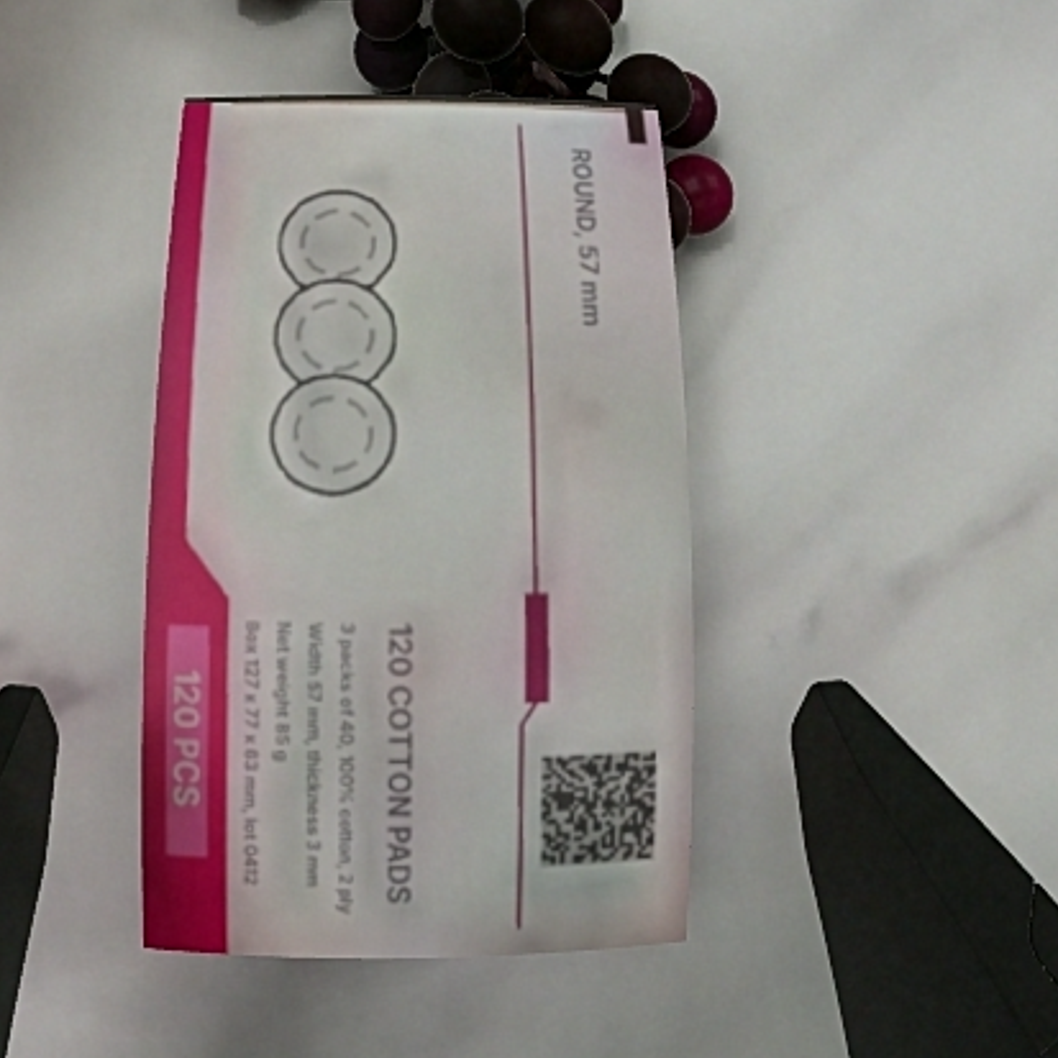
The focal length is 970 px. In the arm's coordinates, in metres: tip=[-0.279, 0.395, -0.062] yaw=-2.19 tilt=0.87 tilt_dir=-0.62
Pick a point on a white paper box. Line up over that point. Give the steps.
White paper box: pixel (434, 272)
Spot straight below the gripper: (421, 710)
Error right in the picture ≈ 0.002 m
Error up in the picture ≈ 0.063 m
Picture right, in the arm's axes = (cos(yaw), sin(yaw)) = (cos(-2.19), sin(-2.19)) = (-0.580, -0.814)
Picture up, in the arm's axes = (-sin(yaw), cos(yaw)) = (0.814, -0.580)
Move = error right × picture right + error up × picture up = 0.002 × (-0.580, -0.814) + 0.063 × (0.814, -0.580) = (0.050, -0.038) m
Target = tip + move = (-0.279, 0.395) + (0.050, -0.038) = (-0.229, 0.357) m
Length of the move = √(0.050² + (-0.038)²) = 0.063 m
Lined up already (within 0.02 m)? 0.063 ≥ 0.02, so no
